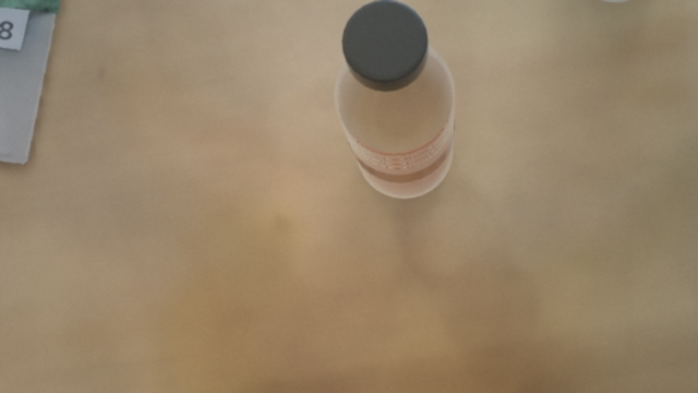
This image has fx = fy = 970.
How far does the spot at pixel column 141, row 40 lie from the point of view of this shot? Around 0.592 m
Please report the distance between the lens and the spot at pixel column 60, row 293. Around 0.569 m
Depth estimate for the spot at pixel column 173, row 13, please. Around 0.593 m
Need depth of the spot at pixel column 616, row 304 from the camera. Around 0.538 m
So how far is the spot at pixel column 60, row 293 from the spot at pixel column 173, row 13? Around 0.181 m
